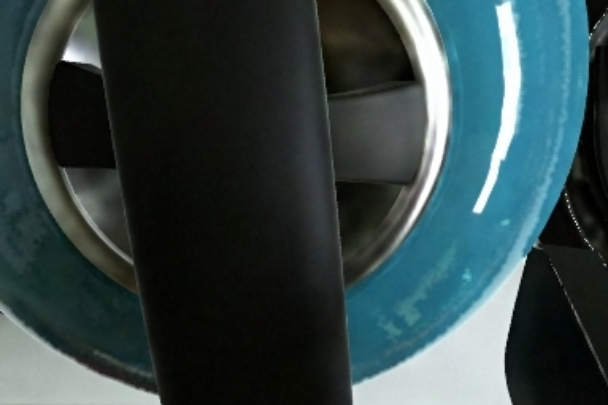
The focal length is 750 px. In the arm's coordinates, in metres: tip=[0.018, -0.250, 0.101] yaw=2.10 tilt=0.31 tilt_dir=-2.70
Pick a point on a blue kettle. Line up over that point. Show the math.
Blue kettle: at (177, 56)
Going straight down, the gripper lands at: (237, 241)
Gap right in the picture ≈ -0.006 m
Gap up in the picture ≈ 0.027 m
Picture right, in the arm's axes = (cos(yaw), sin(yaw)) = (cos(2.10), sin(2.10)) = (-0.505, 0.863)
Picture up, in the arm's axes = (-sin(yaw), cos(yaw)) = (-0.863, -0.505)
Move = gap right * picture right + gap up * picture up = -0.006 * (-0.505, 0.863) + 0.027 * (-0.863, -0.505) = (-0.020, -0.019) m
Goal = tip + move = (0.018, -0.250) + (-0.020, -0.019) = (-0.002, -0.269) m
Length of the move = sqrt((-0.020)^2 + (-0.019)^2) = 0.028 m
Lined up to begin with (within 0.02 m)? 0.028 >= 0.02, so no
